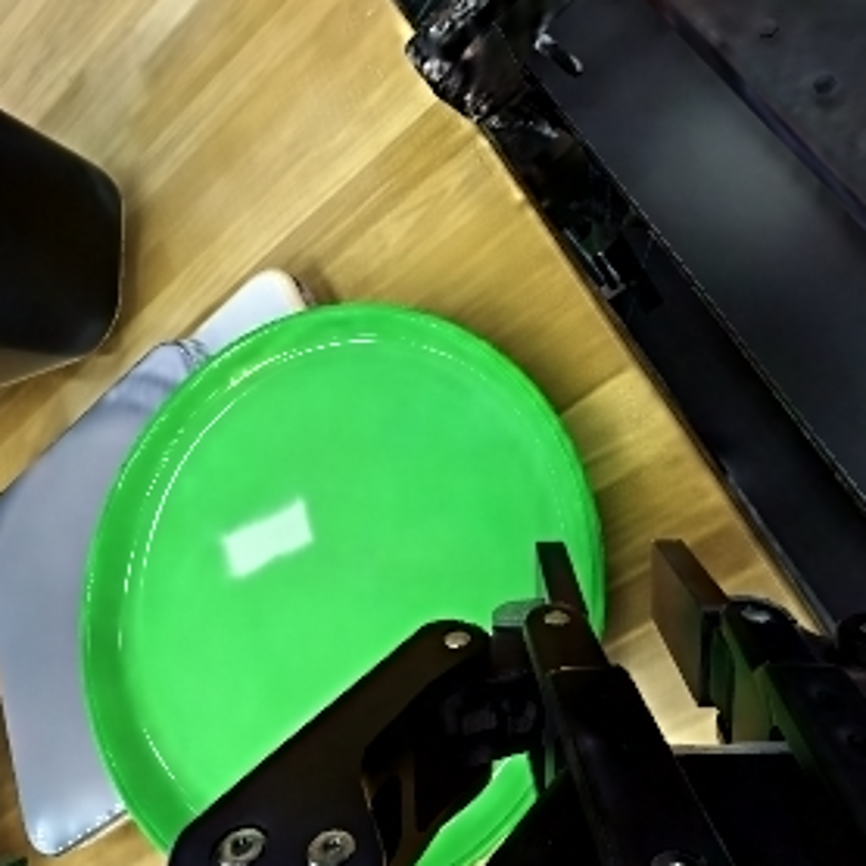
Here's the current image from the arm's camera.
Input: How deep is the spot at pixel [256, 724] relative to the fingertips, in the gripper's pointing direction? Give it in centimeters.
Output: about 2.3cm
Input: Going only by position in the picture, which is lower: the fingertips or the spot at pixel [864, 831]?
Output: the spot at pixel [864, 831]
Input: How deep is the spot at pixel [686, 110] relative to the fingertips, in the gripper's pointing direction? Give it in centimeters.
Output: about 6.4cm
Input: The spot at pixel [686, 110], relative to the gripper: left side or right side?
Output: right
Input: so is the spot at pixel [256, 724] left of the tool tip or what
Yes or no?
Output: yes
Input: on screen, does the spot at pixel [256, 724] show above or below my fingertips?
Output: below
